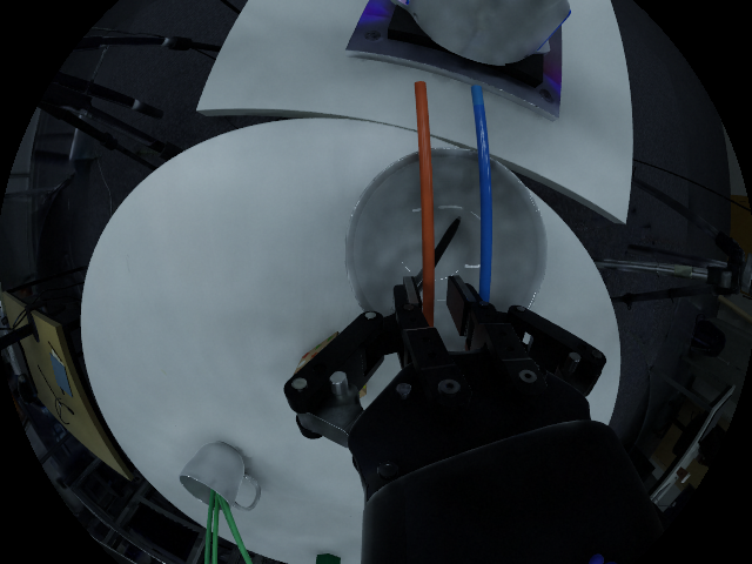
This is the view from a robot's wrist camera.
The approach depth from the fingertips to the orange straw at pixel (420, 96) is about 28 mm.
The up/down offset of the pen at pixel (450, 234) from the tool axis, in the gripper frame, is 22 mm up.
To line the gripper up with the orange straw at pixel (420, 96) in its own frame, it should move 6 mm to the left and 127 mm up.
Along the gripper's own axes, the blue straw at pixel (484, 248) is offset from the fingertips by 38 mm to the right, 28 mm up and 7 mm forward.
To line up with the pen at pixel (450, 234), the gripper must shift right.
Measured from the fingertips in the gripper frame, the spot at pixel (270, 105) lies 148 mm to the left, 155 mm up and 131 mm forward.
